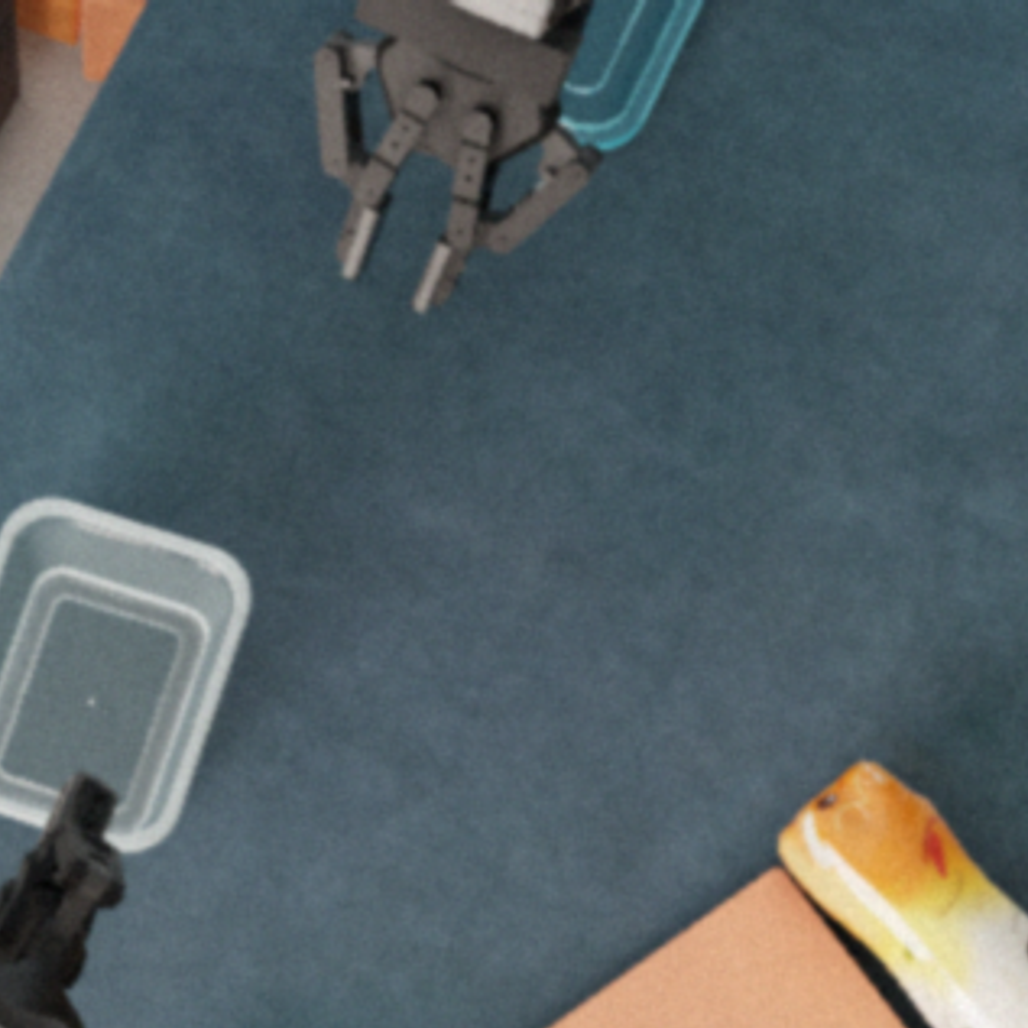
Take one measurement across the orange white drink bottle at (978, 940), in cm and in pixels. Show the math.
Physical size: about 6.3 cm
Opposite edges: (911, 1001), (1018, 905)
Size in the image = sqrt((1018 - 911)^2 + (1001 - 905)^2) = 144 px
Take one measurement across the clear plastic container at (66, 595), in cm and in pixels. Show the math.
Physical size: about 14.4 cm
Opposite edges: (36, 826), (139, 526)
Size in the image = sqrt((139 - 36)^2 + (826 - 526)^2) = 317 px
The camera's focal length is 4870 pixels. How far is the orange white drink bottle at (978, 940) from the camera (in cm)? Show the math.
Depth = focal length * physical size / size in the image = 4870 * 6.3 / 144 = 213.1 cm
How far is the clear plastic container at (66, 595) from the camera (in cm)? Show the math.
Depth = focal length * physical size / size in the image = 4870 * 14.4 / 317 = 221.2 cm
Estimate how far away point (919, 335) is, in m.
2.249
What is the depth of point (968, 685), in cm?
220.8
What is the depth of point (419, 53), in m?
2.103
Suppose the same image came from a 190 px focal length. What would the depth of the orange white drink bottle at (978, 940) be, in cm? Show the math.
Depth = focal length * physical size / size in the image = 190 * 6.3 / 144 = 8.3 cm
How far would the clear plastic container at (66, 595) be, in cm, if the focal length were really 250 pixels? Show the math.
Depth = focal length * physical size / size in the image = 250 * 14.4 / 317 = 11.4 cm
